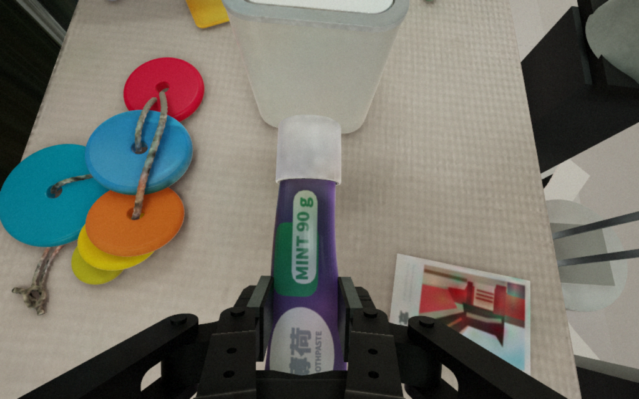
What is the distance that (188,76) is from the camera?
378 mm

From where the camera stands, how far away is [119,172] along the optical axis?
1.030 ft

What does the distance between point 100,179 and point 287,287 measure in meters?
0.273

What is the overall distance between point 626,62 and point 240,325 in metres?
0.553

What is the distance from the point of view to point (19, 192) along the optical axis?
0.327 meters

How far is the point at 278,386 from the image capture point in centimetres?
7.4

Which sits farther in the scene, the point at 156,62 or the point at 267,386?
the point at 156,62

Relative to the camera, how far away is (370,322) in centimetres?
10.4

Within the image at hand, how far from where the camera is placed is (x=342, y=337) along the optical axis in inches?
4.93

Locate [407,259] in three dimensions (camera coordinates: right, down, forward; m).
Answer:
(0.095, 0.065, 0.329)

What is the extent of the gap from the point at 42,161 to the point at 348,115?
0.342m

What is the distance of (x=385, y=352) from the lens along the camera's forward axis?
0.258 feet

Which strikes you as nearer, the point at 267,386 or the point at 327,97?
the point at 267,386

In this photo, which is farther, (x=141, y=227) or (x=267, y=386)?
(x=141, y=227)

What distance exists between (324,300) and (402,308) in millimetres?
202

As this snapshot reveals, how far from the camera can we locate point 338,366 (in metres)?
0.144

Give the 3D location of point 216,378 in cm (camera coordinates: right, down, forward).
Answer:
(-2.3, 4.0, 6.7)
